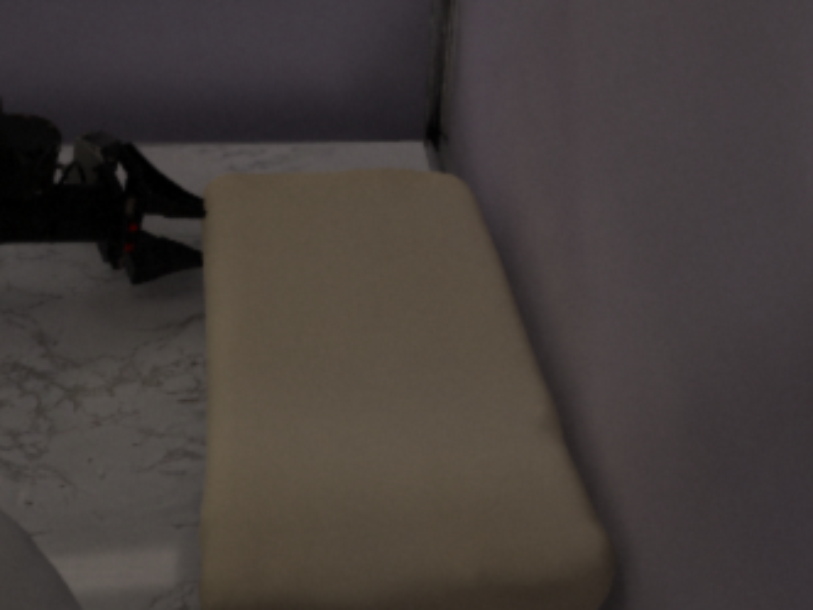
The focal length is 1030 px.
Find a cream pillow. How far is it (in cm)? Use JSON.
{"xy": [336, 540], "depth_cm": 69.4}
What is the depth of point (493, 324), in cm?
88.8
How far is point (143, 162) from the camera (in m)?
1.006
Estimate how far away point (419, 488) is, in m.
0.739
